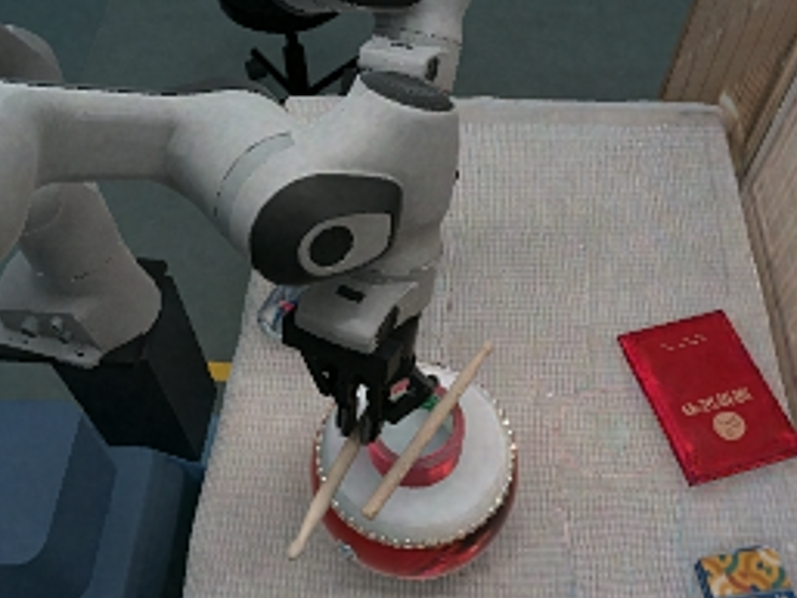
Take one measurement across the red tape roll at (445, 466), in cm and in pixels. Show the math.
Real size ≈ 8.6 cm
Edge pixels: (417, 488), (465, 421)
Size in pixels = √((465 - 417)² + (488 - 421)²) = 82 px
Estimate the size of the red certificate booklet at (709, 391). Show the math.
Real size ≈ 22.1 cm
Edge pixels: (675, 322), (749, 470)
Size in pixels = √((749 - 675)² + (470 - 322)²) = 165 px
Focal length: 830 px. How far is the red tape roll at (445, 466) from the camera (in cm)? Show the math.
Distance from the camera = focal length · real size / size in pixels = 830 · 8.6 / 82 = 87.0 cm
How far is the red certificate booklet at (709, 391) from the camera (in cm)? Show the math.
Distance from the camera = focal length · real size / size in pixels = 830 · 22.1 / 165 = 111.2 cm
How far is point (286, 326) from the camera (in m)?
0.634
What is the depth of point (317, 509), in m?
0.742
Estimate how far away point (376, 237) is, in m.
0.562
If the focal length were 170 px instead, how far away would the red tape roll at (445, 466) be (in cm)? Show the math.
Distance from the camera = focal length · real size / size in pixels = 170 · 8.6 / 82 = 17.8 cm
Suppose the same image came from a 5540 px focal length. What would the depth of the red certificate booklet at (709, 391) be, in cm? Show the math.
Distance from the camera = focal length · real size / size in pixels = 5540 · 22.1 / 165 = 742.0 cm
